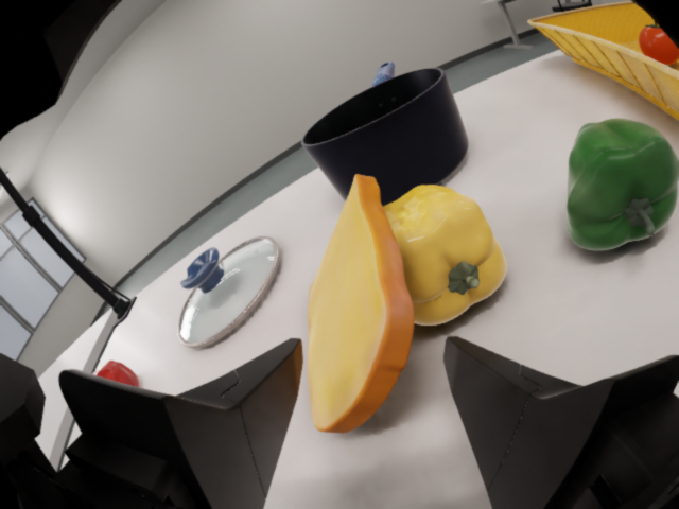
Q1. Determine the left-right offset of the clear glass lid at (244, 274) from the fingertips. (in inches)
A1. Left by 4.9 in.

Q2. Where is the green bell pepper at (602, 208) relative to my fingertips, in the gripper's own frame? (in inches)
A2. Right by 4.7 in / up by 2.2 in / forward by 0.9 in.

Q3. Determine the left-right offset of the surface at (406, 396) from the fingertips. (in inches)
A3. Right by 0.9 in.

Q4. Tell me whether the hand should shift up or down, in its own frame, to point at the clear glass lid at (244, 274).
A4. Down.

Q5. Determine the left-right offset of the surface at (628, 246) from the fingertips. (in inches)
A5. Right by 6.3 in.

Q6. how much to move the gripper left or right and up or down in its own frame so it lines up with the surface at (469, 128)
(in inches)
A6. Right by 5.3 in / up by 5.5 in.

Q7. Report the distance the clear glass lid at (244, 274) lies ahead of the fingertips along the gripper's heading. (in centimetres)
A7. Around 20.4 cm.

